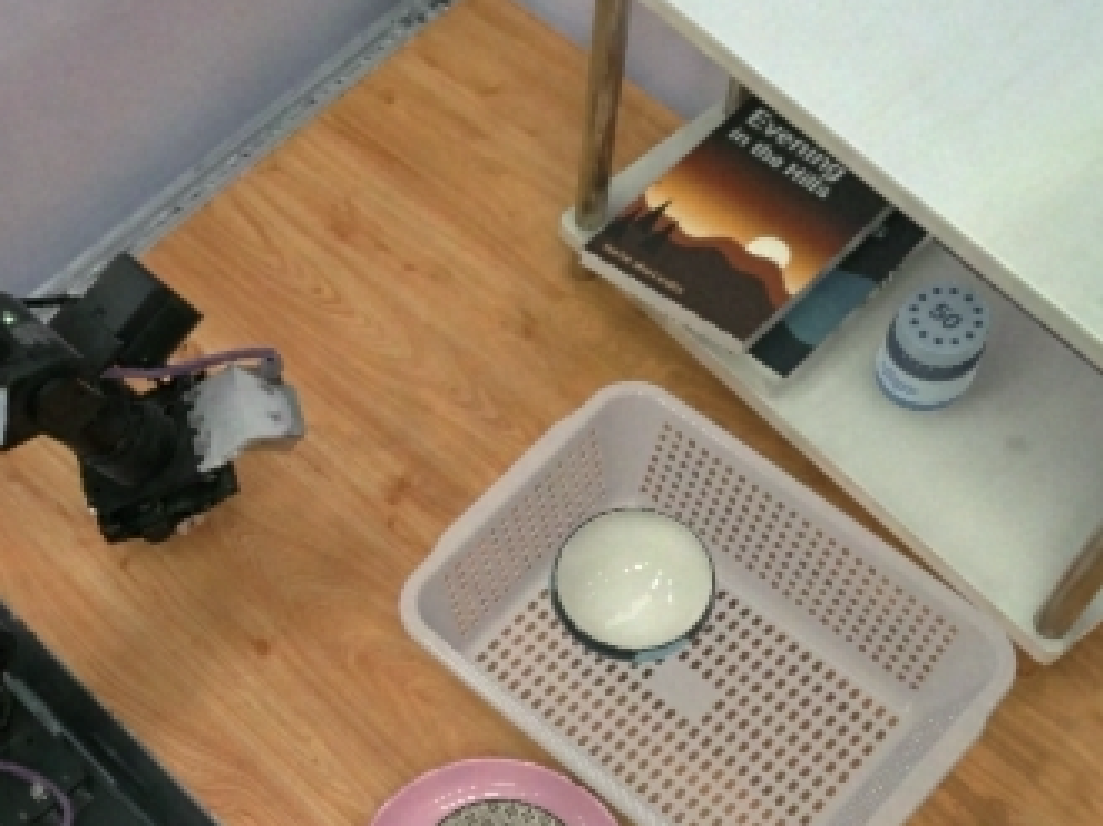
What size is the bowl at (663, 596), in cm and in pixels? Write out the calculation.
True span ≈ 12.1 cm
Opposite edges: (548, 585), (715, 585)
Apparent span = 715 - 548 = 167 px
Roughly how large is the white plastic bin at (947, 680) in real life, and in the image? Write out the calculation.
True span ≈ 35.3 cm
Opposite edges: (505, 474), (918, 805)
Apparent span = √((918 - 505)² + (805 - 474)²) = 529 px
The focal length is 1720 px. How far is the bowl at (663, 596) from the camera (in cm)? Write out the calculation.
Depth = focal length · true span / apparent span = 1720 · 12.1 / 167 = 124.6 cm
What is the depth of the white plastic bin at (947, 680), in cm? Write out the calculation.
Depth = focal length · true span / apparent span = 1720 · 35.3 / 529 = 114.8 cm
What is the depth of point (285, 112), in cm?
150.3
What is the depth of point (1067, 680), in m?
1.228
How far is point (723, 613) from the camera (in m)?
1.272
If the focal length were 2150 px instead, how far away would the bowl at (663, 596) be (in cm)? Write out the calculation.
Depth = focal length · true span / apparent span = 2150 · 12.1 / 167 = 155.8 cm
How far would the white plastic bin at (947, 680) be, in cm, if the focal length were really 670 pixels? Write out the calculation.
Depth = focal length · true span / apparent span = 670 · 35.3 / 529 = 44.7 cm
